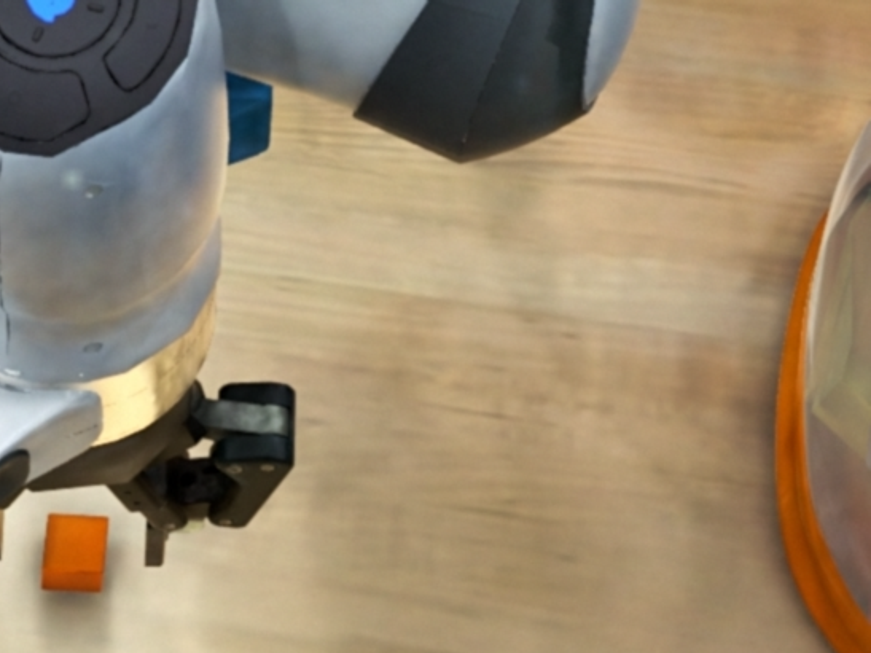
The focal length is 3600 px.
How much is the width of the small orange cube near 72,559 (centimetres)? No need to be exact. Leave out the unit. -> 2
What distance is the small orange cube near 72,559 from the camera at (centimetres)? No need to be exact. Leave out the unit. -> 119
